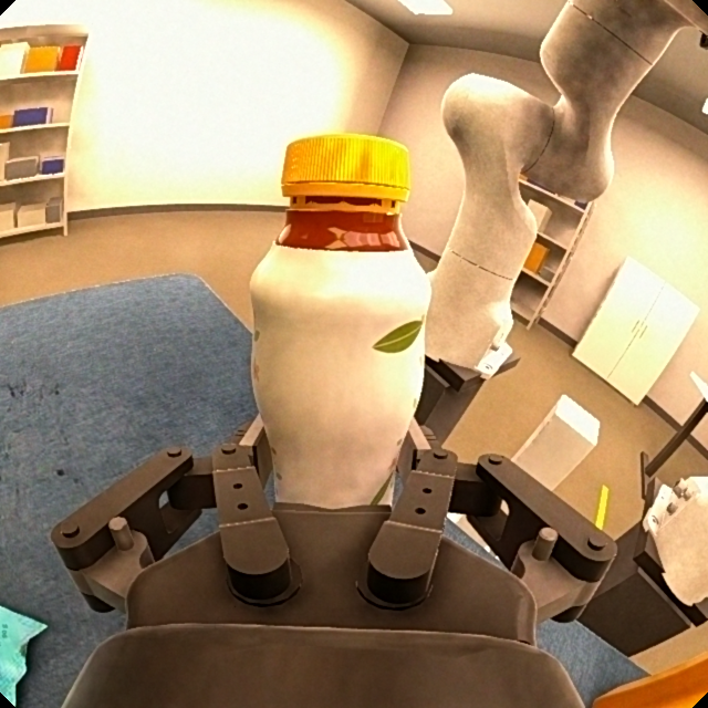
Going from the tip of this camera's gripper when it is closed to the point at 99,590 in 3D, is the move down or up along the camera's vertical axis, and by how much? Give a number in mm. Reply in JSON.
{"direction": "down", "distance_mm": 17}

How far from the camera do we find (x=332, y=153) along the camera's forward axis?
76 millimetres

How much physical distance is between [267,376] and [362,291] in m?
0.039

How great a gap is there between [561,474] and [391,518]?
18.95 inches

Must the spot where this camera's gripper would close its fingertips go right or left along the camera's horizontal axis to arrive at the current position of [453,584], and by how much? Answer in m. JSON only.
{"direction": "right", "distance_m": 0.028}

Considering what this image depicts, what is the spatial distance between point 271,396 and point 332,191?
0.061 meters

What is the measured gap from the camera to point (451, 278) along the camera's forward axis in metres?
0.423

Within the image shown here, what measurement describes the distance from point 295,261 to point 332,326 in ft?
0.066

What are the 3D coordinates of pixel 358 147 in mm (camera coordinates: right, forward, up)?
(1, 75, 53)

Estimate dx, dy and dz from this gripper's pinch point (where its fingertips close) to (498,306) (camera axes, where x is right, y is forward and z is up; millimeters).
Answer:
(203, 275, 101)

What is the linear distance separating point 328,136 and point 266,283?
0.043 m

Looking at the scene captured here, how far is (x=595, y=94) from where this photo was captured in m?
0.206

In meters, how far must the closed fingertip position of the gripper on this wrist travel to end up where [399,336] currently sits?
0.073

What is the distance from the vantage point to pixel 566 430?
0.401 m

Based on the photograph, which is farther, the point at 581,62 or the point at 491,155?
the point at 491,155

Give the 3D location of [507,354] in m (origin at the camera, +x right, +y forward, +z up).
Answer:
(0.261, 0.534, -0.001)

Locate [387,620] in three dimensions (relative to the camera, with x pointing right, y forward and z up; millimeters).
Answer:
(6, 46, -46)

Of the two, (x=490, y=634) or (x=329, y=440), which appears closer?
(x=490, y=634)

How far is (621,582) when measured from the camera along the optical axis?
250 millimetres

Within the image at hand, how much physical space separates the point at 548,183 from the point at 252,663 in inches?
19.29

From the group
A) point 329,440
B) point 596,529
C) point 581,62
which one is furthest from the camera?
point 581,62

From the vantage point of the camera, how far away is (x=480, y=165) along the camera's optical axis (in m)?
0.342

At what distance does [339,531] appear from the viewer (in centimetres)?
7.1

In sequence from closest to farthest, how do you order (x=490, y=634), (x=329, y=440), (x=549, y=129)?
(x=490, y=634), (x=329, y=440), (x=549, y=129)

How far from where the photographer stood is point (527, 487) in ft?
0.278

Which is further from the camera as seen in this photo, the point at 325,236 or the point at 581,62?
the point at 581,62

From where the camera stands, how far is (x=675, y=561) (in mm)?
208
